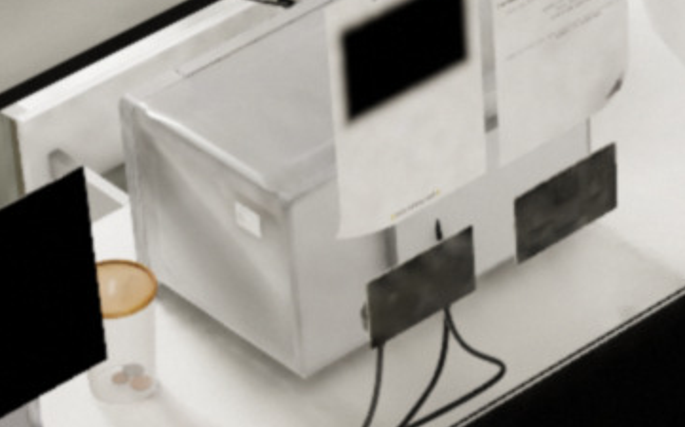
So how far away from us is the spot at (x=274, y=126) in this picture? 4.19 m
How much distance lies between the spot at (x=167, y=97) and the spot at (x=374, y=283), point to point? 0.41 m
Determine the distance from the spot at (x=274, y=126) to the spot at (x=54, y=416). 0.40 m
Looking at this photo, what's the depth of the spot at (x=240, y=27)? 4.98 m
How far is the spot at (x=397, y=46) from the spot at (x=570, y=422)? 0.63 m
